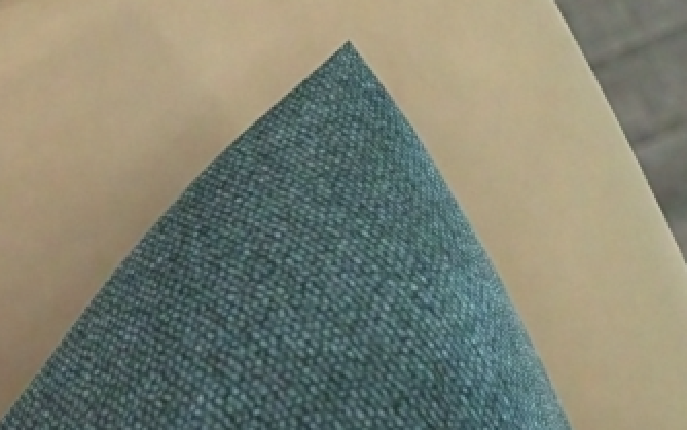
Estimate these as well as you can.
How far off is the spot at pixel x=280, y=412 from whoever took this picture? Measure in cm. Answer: Approx. 17.7 centimeters
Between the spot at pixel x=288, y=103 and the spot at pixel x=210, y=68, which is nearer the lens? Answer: The spot at pixel x=288, y=103
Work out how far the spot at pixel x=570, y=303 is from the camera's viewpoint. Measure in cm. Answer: Approx. 29.2 centimeters
